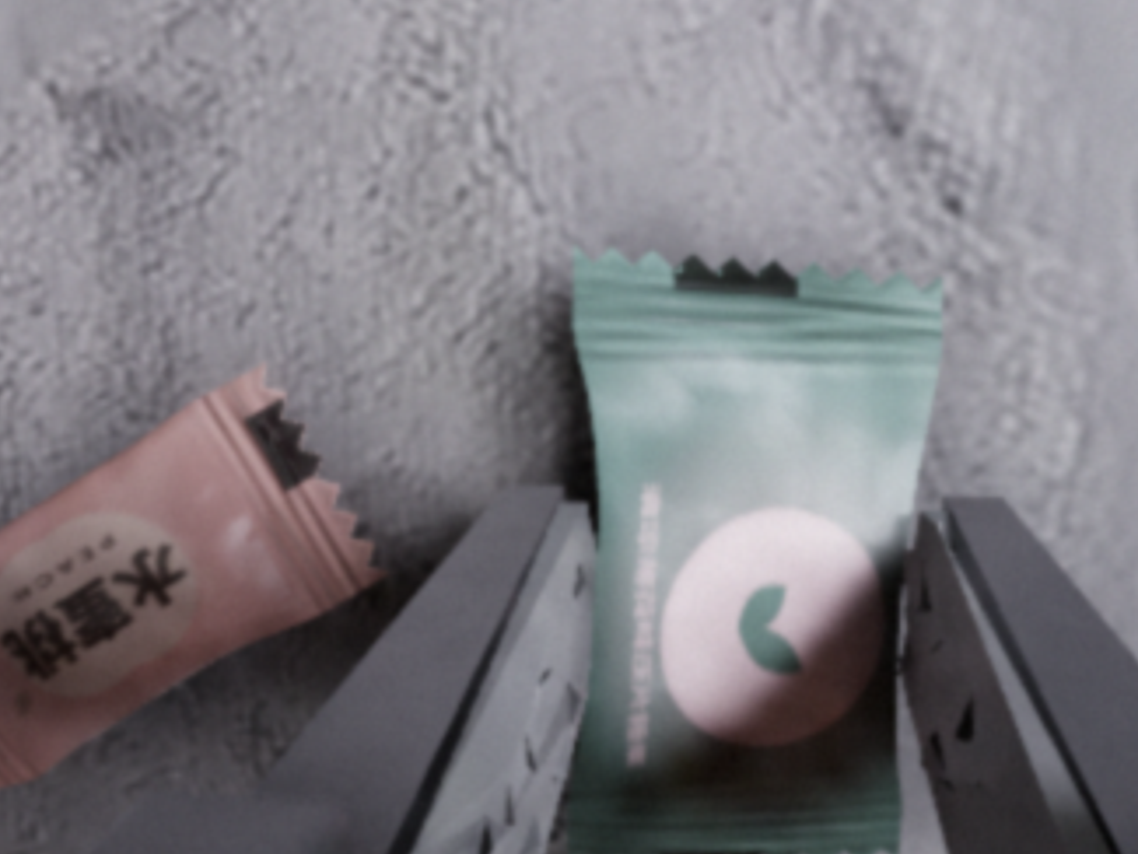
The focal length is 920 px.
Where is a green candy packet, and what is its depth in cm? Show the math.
Pixel: (716, 516)
Edge pixels: (595, 557), (902, 561)
Apparent size = sqrt((902 - 595)^2 + (561 - 557)^2) = 307 px
Physical size: about 2.3 cm
Depth = focal length * physical size / apparent size = 920 * 2.3 / 307 = 6.9 cm
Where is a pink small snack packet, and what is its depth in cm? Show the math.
Pixel: (15, 694)
Edge pixels: (52, 494), (169, 689)
Apparent size = sqrt((169 - 52)^2 + (689 - 494)^2) = 227 px
Physical size: about 2.1 cm
Depth = focal length * physical size / apparent size = 920 * 2.1 / 227 = 8.5 cm
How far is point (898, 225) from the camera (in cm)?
7.9
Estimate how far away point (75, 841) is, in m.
0.093
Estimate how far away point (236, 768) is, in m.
0.093
